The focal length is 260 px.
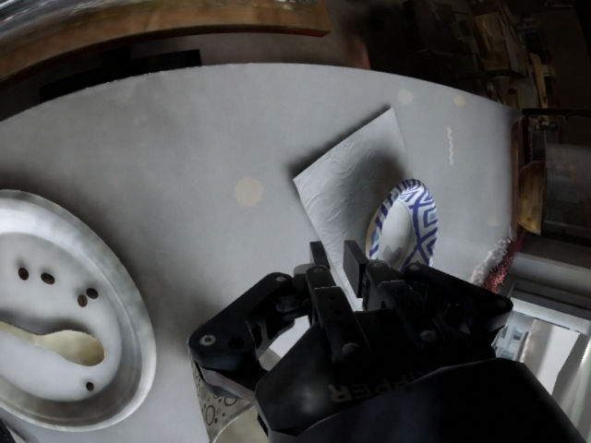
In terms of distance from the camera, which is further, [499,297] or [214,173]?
[214,173]

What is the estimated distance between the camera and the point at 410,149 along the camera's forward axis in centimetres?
33.1

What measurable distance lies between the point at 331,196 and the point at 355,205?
3.6cm

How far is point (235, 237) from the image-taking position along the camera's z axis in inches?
8.47

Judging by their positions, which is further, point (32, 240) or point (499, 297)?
point (32, 240)

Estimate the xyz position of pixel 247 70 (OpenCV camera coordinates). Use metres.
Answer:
(-0.041, -0.129, 0.195)

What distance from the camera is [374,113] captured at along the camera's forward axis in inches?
11.14

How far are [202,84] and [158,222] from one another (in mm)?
114

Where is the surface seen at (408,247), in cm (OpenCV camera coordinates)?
(16.2, 3.8, 34.8)

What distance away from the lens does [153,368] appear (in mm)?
171

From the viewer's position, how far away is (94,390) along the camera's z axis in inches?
6.00

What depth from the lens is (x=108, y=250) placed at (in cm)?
14.5

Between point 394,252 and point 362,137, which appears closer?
point 362,137

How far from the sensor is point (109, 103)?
14.2cm

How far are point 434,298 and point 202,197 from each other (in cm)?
17.4

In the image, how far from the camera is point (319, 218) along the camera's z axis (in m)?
0.258

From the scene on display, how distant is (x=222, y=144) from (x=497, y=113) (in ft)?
2.742
